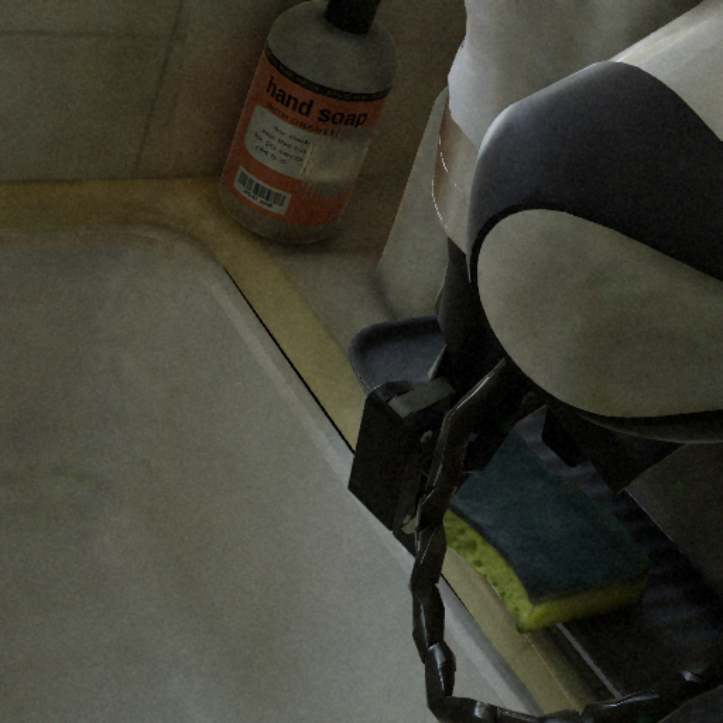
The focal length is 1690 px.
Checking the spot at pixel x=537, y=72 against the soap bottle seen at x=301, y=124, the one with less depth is the spot at pixel x=537, y=72.
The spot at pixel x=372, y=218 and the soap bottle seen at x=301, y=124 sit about 117 mm from each other.
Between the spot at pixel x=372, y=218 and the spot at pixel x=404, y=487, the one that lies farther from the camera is the spot at pixel x=372, y=218.
